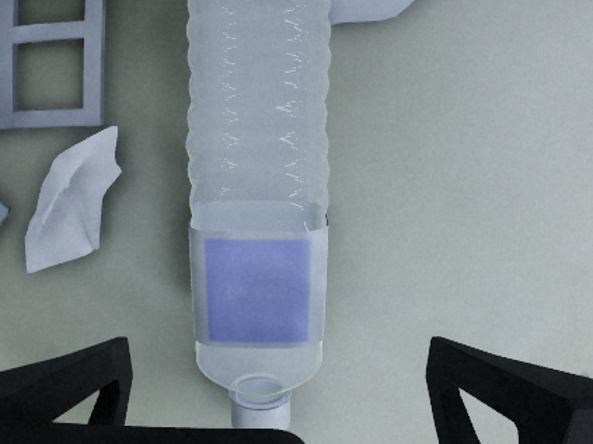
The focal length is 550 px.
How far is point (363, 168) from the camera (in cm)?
23.7
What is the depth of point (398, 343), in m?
0.271
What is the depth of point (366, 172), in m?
0.238
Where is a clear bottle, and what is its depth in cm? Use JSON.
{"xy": [274, 324], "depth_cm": 20.7}
